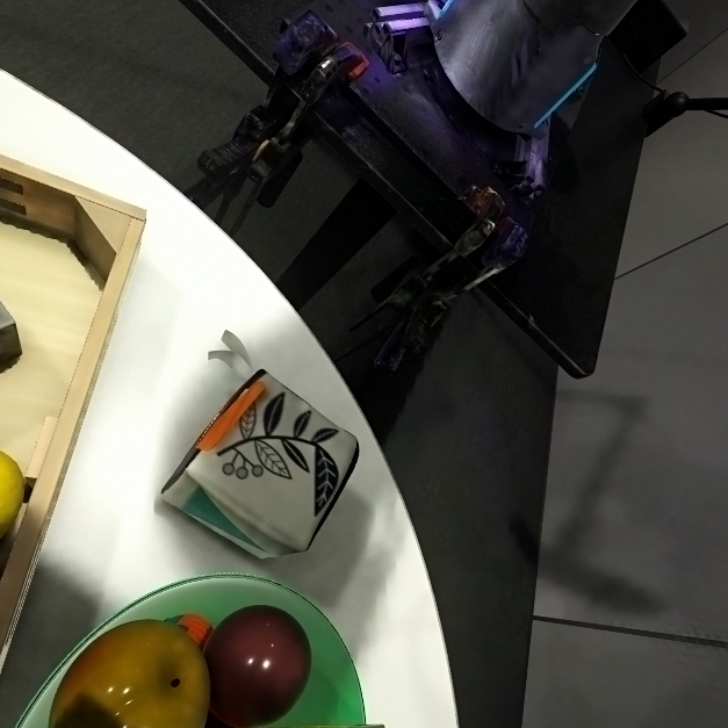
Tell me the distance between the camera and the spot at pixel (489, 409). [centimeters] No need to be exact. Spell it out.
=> One hundred fifty-three centimetres
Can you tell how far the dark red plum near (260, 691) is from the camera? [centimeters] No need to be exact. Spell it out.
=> Twenty-one centimetres
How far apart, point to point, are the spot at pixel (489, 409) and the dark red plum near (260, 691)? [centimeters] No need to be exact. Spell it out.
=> One hundred thirty-nine centimetres
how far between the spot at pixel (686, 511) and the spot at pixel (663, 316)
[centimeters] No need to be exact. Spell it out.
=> Sixty-six centimetres
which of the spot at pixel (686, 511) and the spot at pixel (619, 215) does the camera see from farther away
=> The spot at pixel (686, 511)
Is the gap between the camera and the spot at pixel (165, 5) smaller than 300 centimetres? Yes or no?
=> Yes
